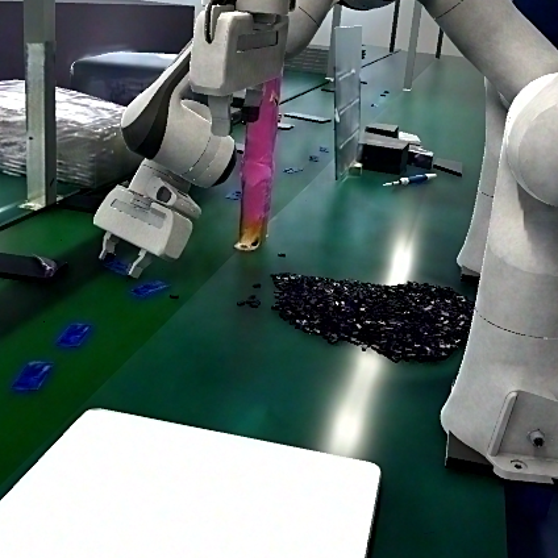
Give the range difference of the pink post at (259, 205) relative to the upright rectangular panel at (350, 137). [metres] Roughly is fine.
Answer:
Roughly -0.7m
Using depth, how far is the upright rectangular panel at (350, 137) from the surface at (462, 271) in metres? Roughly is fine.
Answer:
Roughly 0.9m
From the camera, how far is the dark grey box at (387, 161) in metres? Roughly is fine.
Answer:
Roughly 2.0m
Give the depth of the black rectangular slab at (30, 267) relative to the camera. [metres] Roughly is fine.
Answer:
Roughly 1.2m
